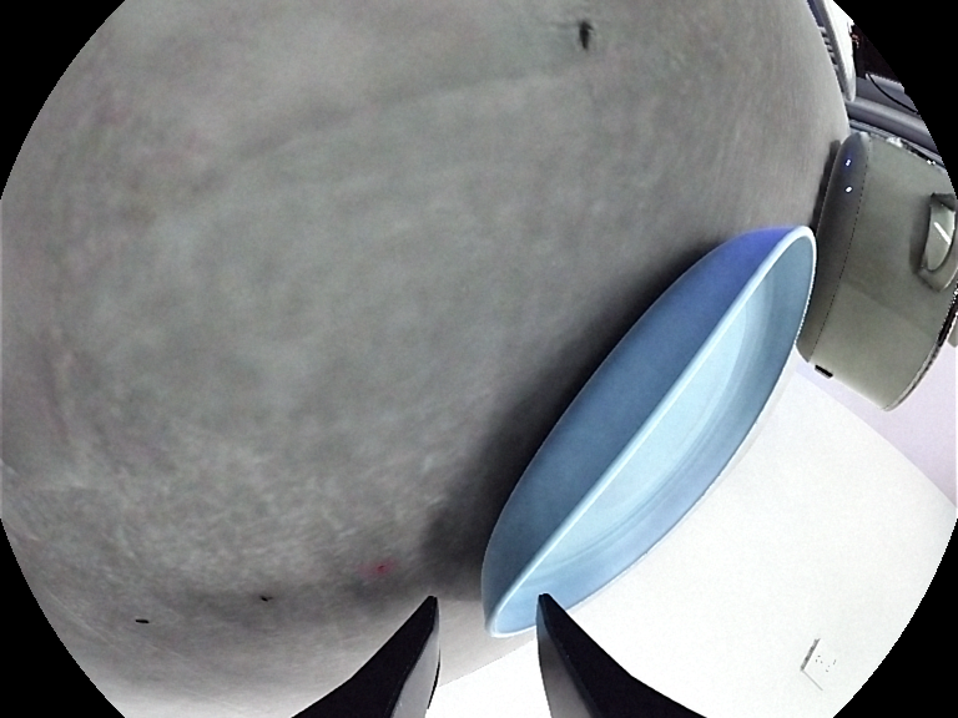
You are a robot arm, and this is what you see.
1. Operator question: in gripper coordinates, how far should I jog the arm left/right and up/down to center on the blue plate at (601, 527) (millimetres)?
Shift 62mm right and 39mm down.
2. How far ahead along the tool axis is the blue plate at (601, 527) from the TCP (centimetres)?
7.8cm more.
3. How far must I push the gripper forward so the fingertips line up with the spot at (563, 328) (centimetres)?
0.7cm more.
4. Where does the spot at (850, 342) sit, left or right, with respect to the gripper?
Right, as far as I can tell.
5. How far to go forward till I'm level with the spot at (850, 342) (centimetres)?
Estimated 9.2cm.
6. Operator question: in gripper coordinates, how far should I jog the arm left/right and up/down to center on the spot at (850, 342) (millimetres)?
The gripper should go 282mm right and 62mm up.
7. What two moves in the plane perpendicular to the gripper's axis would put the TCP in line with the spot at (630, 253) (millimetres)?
Move the gripper 31mm right and 88mm up.
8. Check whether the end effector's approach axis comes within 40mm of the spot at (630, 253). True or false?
False.
